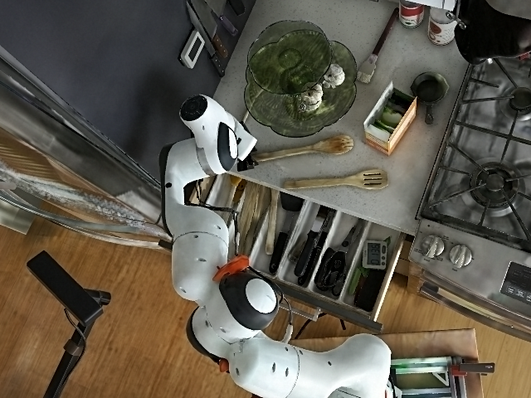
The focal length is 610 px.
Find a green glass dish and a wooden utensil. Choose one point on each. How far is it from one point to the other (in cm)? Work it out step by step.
Green glass dish: pixel (277, 51), depth ≈ 151.6 cm
Wooden utensil: pixel (359, 183), depth ≈ 161.7 cm
Gap across the image ≈ 39.3 cm
Depth gap = 161.7 - 151.6 = 10.1 cm
Total distance = sqrt(gap across the image^2 + depth gap^2) = sqrt(39.3^2 + 10.1^2) = 40.6 cm
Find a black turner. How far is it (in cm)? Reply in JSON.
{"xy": [290, 201], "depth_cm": 177.8}
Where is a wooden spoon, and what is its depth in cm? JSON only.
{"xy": [332, 145], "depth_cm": 166.2}
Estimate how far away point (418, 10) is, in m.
1.642
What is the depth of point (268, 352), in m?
1.125
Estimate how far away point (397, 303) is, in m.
2.394
